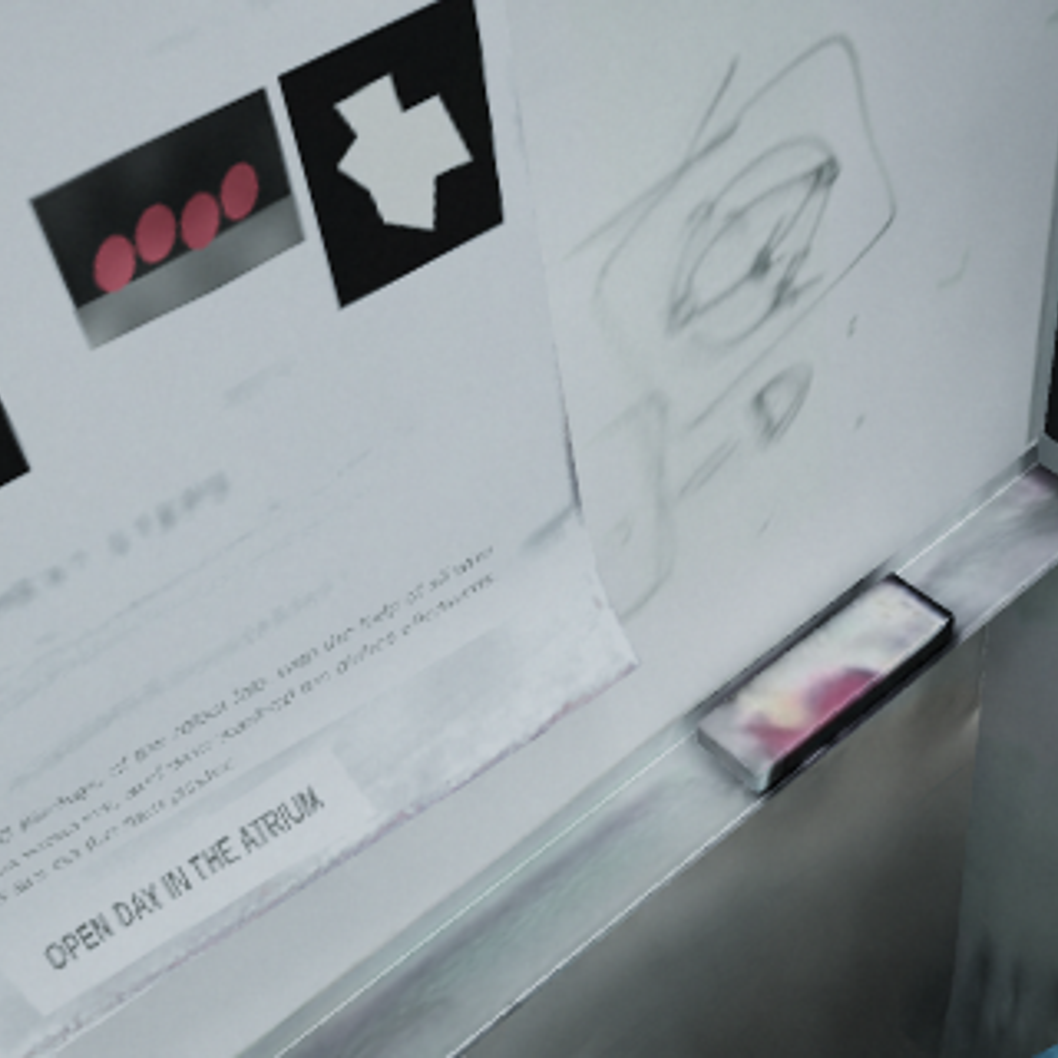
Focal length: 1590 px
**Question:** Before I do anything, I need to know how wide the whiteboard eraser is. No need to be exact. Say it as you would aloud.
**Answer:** five centimetres

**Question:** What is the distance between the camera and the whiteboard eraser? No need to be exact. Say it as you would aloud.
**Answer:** seventy-nine centimetres

